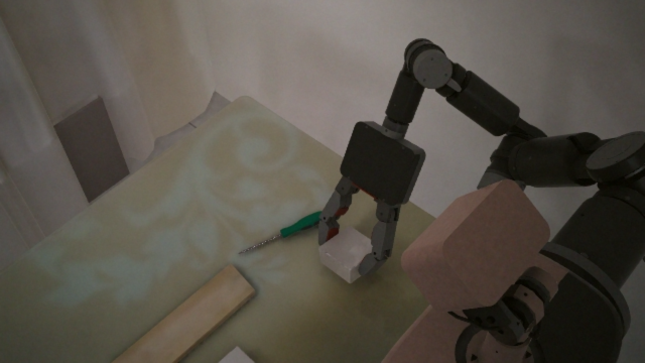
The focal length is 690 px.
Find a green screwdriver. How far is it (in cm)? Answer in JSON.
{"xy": [313, 218], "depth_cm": 145.8}
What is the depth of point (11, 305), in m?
1.372
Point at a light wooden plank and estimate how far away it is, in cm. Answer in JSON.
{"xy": [206, 312], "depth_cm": 133.4}
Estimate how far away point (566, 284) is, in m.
0.760
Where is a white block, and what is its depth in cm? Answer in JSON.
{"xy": [349, 248], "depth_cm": 134.8}
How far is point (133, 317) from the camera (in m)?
1.349
